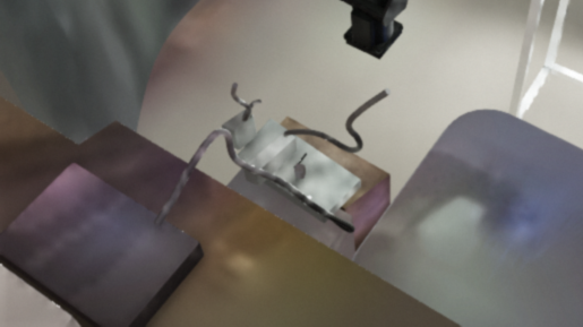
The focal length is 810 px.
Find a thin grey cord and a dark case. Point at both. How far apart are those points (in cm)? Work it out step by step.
Thin grey cord: pixel (168, 205), depth: about 102.9 cm
Dark case: pixel (134, 276), depth: about 99.1 cm
Offset across the image: about 8.9 cm
Depth offset = 102.9 - 99.1 = 3.8 cm
Total distance = sqrt(offset across the image^2 + depth offset^2) = sqrt(8.9^2 + 3.8^2) = 9.7 cm
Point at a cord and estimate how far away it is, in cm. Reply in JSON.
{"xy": [361, 109], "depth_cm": 101.5}
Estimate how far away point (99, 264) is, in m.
1.002
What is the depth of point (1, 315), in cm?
83.6
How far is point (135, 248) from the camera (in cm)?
101.3
